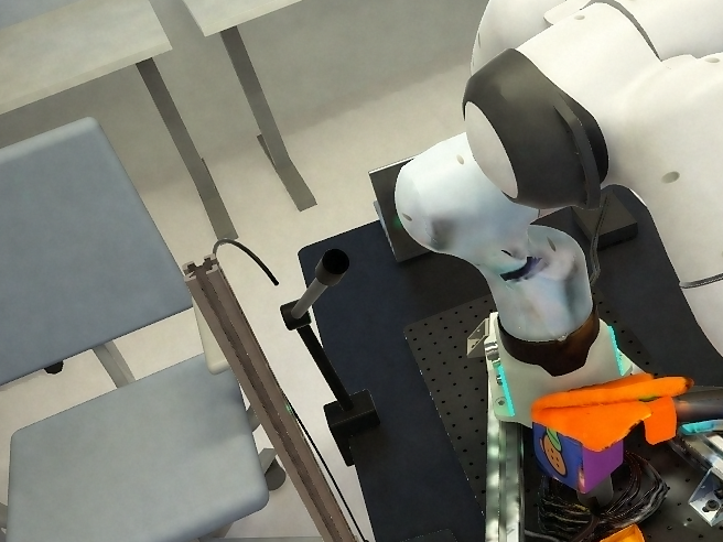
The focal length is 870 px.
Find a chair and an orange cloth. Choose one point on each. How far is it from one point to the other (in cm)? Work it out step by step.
Chair: at (44, 216), depth: about 157.3 cm
Orange cloth: at (660, 421), depth: about 100.3 cm
Gap across the image: about 104.1 cm
Depth gap = 157.3 - 100.3 = 57.0 cm
Straight-line distance = sqrt(gap across the image^2 + depth gap^2) = sqrt(104.1^2 + 57.0^2) = 118.7 cm
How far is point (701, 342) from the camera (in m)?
1.22
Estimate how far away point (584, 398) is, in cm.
97.5
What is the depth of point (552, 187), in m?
0.52
